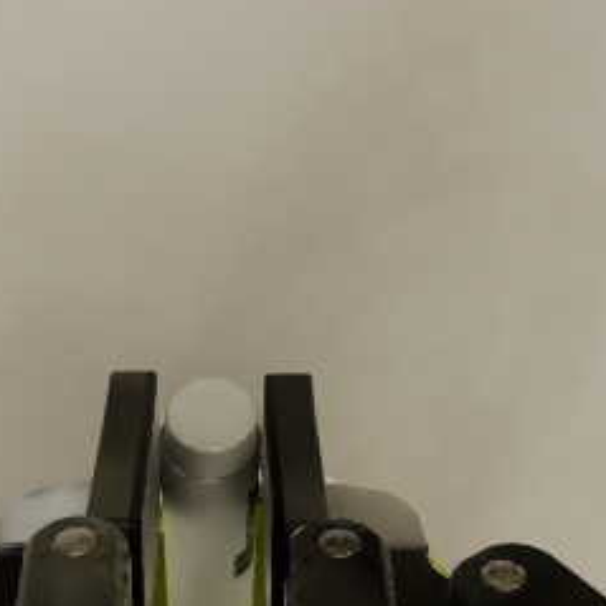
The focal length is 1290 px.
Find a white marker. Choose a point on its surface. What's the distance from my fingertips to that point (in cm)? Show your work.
Where the fingertips would meet: at (210, 431), depth ≈ 19.3 cm
White marker: at (206, 513), depth ≈ 18.4 cm
Forward = object depth - fingertip depth = 18.4 - 19.3 = -0.9 cm
Right of the fingertips ≈ 0.0 cm
Down from the fingertips ≈ 1.1 cm
Distance = √(forward² + right² + down²) = √((-0.9)² + 0.0² + 1.1²) = 1.4 cm
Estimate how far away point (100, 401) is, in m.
0.32
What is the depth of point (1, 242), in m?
0.32
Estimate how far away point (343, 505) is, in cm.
16.4
